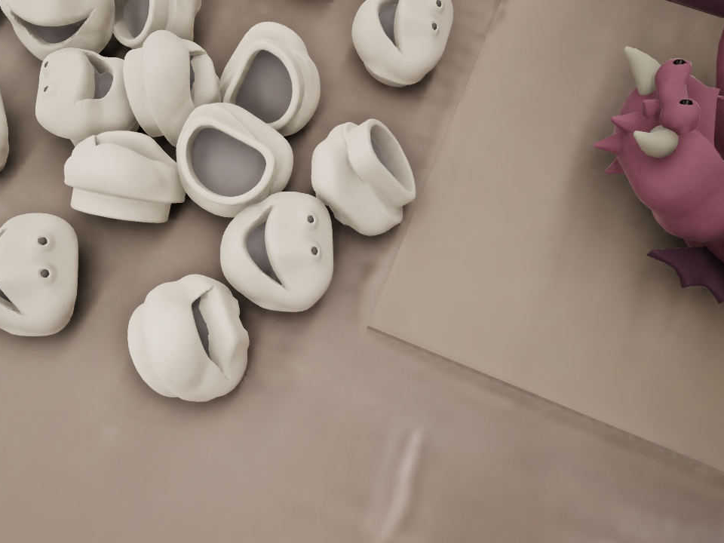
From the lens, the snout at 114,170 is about 10.5 cm away.
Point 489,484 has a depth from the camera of 11.4 cm.
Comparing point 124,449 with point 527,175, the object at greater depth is point 527,175.
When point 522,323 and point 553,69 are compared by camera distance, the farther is point 553,69.
